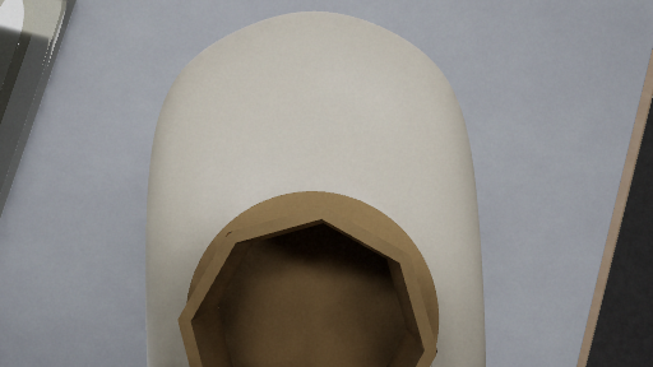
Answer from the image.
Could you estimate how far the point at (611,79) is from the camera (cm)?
Looks like 29.0 cm.
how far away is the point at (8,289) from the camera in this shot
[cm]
The point at (8,289) sits about 28.5 cm away.
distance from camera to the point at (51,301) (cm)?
28.5 cm, roughly.
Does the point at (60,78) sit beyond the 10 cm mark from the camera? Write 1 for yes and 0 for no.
1
